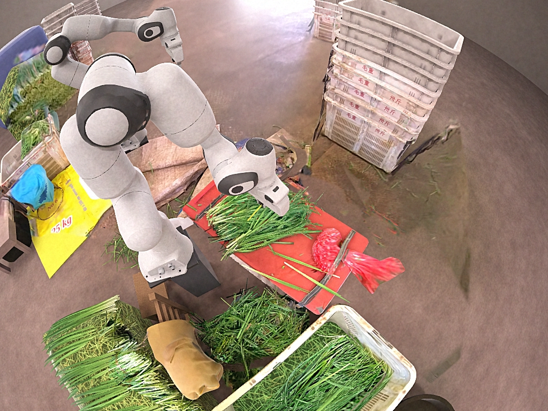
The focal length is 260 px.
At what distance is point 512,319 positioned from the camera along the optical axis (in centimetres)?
104.8

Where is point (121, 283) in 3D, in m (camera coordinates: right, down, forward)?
(-0.857, 0.440, 1.224)

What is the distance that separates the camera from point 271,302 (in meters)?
1.006

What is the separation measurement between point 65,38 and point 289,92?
5.825ft

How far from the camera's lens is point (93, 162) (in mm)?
385

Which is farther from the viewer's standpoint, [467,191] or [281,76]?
[281,76]

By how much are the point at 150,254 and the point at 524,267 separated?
2321 mm

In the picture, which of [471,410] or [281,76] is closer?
[471,410]

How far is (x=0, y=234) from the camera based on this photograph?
1064mm

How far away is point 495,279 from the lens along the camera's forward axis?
120.5 cm

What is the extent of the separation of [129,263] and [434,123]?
2.587 m

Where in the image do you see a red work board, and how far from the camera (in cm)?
[290,275], 91.3 cm

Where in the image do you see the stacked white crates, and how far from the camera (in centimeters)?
(382, 140), 144.4 centimeters

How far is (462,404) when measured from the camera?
840mm

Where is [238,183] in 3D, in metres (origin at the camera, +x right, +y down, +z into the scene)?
(-0.090, -0.056, 0.645)

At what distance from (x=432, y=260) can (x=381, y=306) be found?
445 millimetres

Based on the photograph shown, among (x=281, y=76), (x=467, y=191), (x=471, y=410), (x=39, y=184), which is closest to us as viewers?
(x=471, y=410)

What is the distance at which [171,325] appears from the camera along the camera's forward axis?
74.1 centimetres

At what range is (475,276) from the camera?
4.028ft
